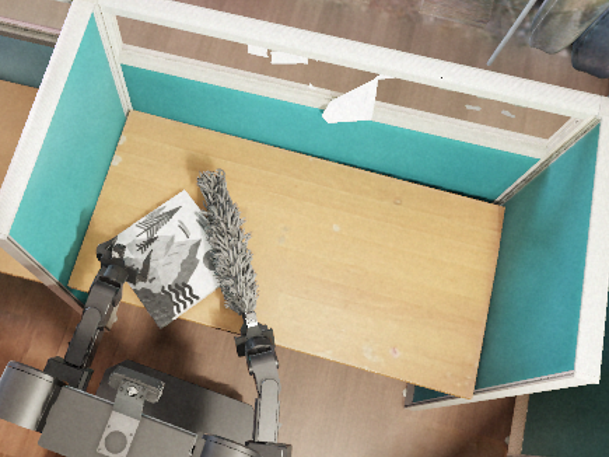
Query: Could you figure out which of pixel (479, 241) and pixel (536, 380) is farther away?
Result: pixel (479, 241)
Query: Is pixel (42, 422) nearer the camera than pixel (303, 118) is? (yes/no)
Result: Yes
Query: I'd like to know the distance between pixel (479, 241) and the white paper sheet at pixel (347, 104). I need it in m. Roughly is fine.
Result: 0.6
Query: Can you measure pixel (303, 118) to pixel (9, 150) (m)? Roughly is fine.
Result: 0.9
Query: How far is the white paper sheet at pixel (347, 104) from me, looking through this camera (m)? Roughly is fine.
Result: 1.6
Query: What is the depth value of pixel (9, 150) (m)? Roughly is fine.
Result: 1.7
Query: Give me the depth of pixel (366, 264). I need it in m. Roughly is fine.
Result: 1.8
